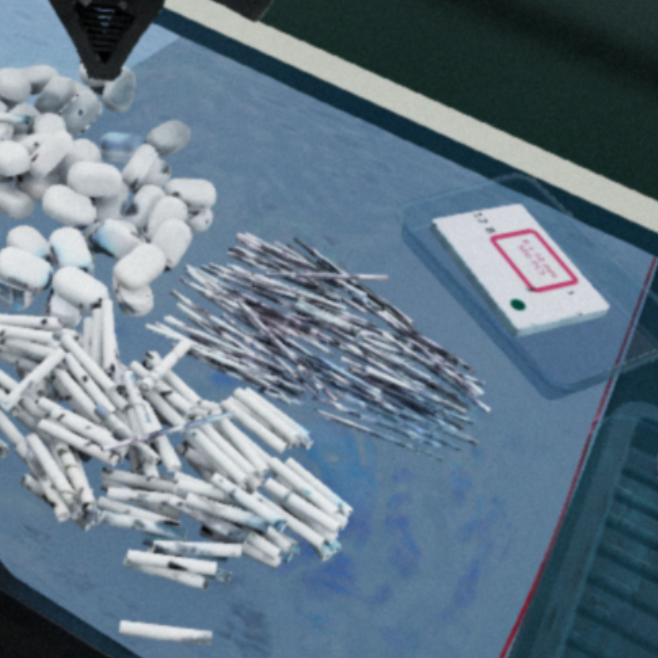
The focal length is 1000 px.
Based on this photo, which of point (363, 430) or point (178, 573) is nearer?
point (178, 573)

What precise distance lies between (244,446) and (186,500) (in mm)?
45

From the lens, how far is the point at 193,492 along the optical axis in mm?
476

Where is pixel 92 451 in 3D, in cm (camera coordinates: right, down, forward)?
(-11.4, 5.9, 47.1)

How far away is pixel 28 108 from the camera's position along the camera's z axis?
65.9 cm

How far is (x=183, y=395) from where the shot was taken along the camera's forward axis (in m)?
0.516

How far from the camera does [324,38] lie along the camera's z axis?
33.60 inches

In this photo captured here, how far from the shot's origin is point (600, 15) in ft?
3.249

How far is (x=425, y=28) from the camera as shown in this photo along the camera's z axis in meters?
0.901

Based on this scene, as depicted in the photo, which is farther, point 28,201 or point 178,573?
point 28,201

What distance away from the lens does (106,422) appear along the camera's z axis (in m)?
0.485

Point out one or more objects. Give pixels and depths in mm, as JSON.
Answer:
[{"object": "clear box", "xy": [557, 366], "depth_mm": 623}]

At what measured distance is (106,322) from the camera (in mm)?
523

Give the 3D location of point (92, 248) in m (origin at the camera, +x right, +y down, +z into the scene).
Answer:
(-0.141, -0.048, 0.590)

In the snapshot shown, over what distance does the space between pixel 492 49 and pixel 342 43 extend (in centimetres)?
14.0

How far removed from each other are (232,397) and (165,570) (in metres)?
0.107

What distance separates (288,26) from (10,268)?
1.334 ft
